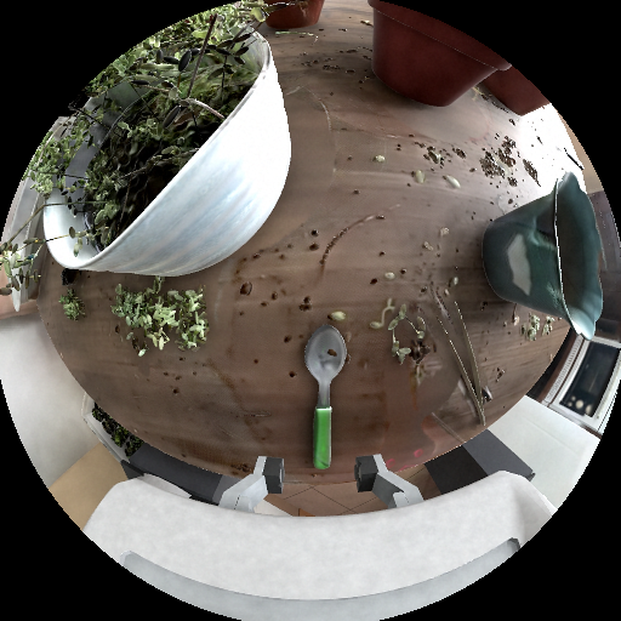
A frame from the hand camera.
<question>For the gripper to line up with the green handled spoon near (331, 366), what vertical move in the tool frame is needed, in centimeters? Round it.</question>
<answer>Looks like 5 cm up.</answer>
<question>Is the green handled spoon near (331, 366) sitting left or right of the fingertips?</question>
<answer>That's right.</answer>
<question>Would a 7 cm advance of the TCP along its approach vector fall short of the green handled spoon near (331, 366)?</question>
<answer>No</answer>
